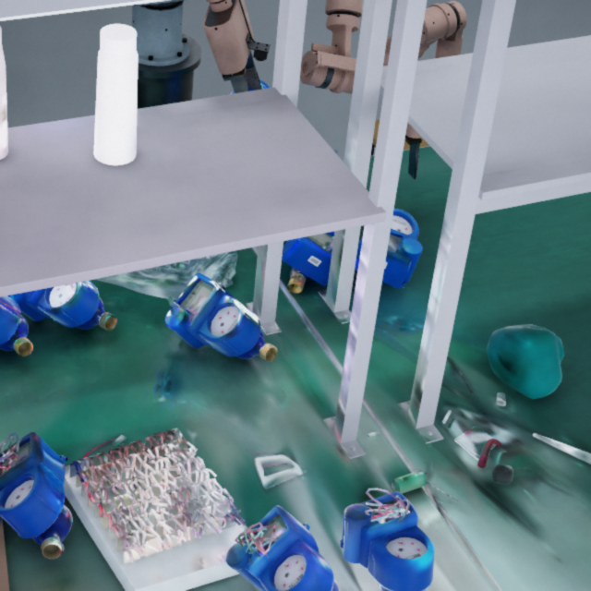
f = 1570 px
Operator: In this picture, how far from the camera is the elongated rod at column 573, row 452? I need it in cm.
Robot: 261 centimetres
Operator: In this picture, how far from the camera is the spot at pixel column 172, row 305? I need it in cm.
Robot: 270 centimetres
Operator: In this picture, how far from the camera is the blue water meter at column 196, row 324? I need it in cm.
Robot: 269 centimetres
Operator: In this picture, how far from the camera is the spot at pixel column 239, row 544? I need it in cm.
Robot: 228 centimetres
